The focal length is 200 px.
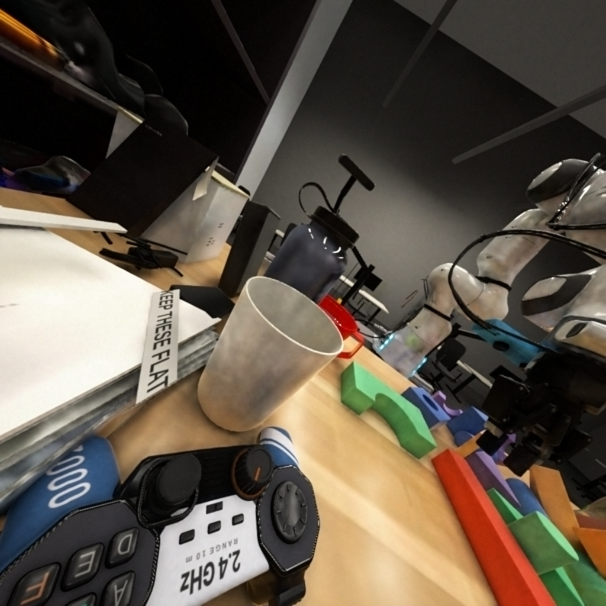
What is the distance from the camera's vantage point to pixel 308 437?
222 mm

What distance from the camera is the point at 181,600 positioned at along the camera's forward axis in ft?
0.26

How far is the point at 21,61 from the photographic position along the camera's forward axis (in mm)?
356

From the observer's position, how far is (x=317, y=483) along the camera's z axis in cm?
18.8

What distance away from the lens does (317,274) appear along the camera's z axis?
24.8 cm

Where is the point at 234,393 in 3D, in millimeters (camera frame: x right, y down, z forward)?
(-53, 70, 154)

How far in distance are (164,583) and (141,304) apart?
0.530 ft

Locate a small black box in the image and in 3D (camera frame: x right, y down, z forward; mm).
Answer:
(242, 257), at (-96, -72, 322)

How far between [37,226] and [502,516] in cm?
60.8

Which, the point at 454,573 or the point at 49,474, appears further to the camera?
the point at 454,573

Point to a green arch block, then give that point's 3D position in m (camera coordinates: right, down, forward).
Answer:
(408, 432), at (0.162, 0.199, 0.309)

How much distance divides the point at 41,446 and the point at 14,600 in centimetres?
4.7

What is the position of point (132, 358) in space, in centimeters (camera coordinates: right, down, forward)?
(-10.6, 3.5, 12.5)

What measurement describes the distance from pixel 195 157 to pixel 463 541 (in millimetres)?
576

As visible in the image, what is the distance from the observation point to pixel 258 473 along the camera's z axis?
11.7cm

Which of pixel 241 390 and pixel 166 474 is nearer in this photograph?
pixel 166 474

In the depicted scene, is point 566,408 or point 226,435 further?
point 566,408

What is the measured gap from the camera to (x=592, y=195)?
0.40 metres

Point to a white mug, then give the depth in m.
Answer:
[266,356], 0.135 m

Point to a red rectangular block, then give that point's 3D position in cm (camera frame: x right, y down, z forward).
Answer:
(497, 547), at (21.2, 26.5, 21.8)

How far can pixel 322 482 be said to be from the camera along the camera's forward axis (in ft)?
0.63
